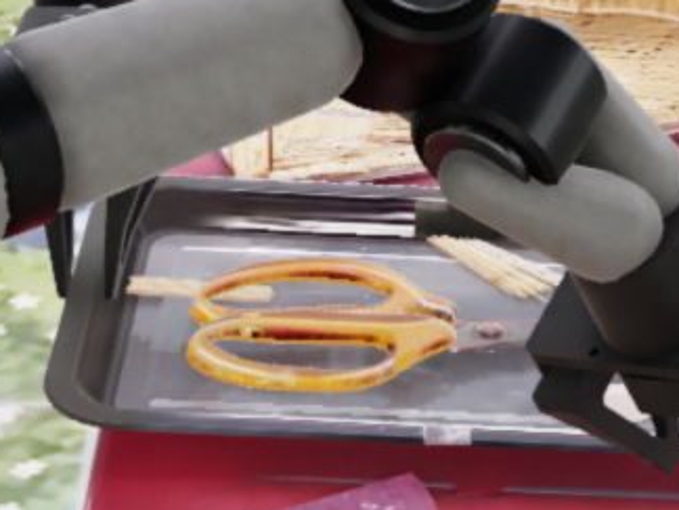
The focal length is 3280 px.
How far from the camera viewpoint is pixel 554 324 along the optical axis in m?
1.240

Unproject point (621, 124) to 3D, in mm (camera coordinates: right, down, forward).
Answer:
(102, -47, 1180)

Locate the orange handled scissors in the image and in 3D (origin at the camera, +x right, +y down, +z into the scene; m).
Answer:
[206, 357], at (-0.057, 0.044, 1.401)

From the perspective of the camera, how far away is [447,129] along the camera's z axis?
1155 mm

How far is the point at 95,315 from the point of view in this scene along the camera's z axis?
4.720 ft

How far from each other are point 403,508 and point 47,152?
0.323 m

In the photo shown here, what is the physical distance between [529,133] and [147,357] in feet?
1.104

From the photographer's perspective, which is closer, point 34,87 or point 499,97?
point 34,87

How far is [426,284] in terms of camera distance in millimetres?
1487

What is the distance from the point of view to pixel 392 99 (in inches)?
45.61

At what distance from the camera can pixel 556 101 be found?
1.156 m

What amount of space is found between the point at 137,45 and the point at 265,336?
349 millimetres

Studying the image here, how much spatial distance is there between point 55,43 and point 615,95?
21.9 cm

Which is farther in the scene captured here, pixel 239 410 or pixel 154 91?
pixel 239 410

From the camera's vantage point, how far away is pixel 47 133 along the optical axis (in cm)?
106.6

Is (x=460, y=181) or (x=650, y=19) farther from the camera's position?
(x=650, y=19)

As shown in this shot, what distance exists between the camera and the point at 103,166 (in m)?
1.083

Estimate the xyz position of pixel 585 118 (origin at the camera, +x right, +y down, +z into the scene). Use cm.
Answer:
(8.8, -4.9, 116.9)
